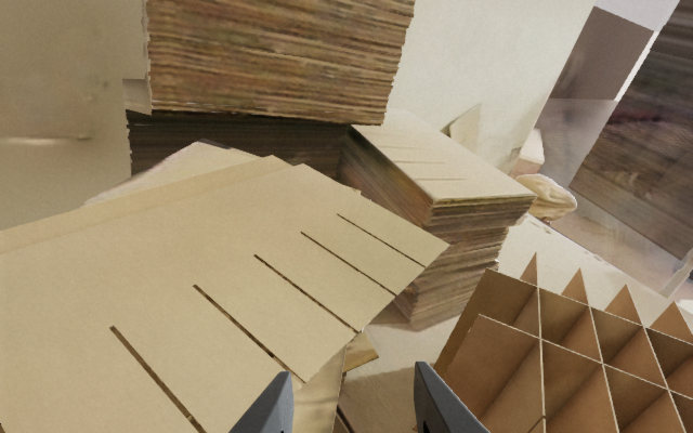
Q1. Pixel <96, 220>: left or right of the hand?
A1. left

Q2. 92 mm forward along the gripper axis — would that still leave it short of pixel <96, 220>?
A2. yep

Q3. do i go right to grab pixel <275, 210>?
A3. nope

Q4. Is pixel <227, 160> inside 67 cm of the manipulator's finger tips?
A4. yep

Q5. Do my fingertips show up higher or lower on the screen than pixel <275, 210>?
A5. lower

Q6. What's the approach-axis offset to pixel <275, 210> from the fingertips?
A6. 9.5 in

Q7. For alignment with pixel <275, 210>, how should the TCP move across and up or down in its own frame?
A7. left 2.8 in, down 1.6 in

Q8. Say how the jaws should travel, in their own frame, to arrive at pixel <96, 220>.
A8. left 7.8 in, down 1.0 in, forward 7.1 in

